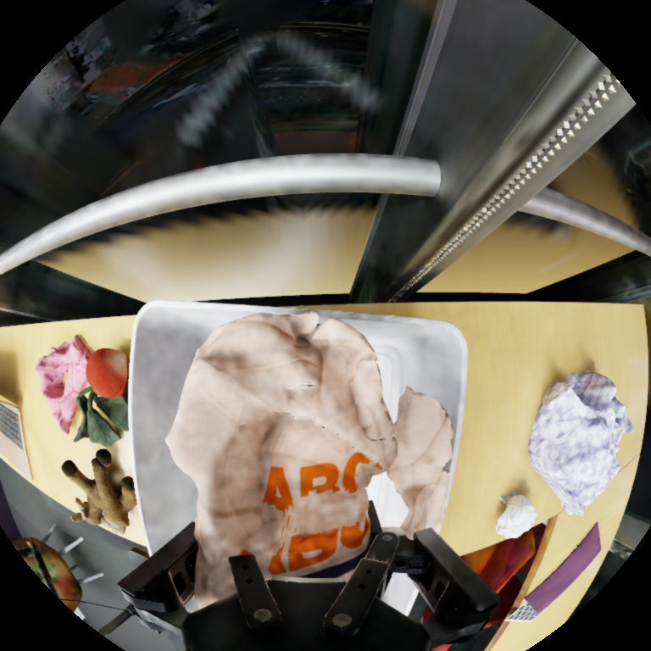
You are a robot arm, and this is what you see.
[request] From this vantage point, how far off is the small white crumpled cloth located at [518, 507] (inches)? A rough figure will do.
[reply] 10 inches from the camera.
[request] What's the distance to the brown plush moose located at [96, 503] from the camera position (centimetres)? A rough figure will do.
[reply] Close to 27 centimetres.
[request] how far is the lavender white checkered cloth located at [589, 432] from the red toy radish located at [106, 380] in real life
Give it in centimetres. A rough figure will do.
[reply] It's about 73 centimetres.
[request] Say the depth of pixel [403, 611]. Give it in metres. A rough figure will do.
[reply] Its depth is about 0.16 metres.
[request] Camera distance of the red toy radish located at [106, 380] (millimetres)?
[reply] The depth is 283 millimetres.
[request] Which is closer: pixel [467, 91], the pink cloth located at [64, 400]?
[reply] It's pixel [467, 91].
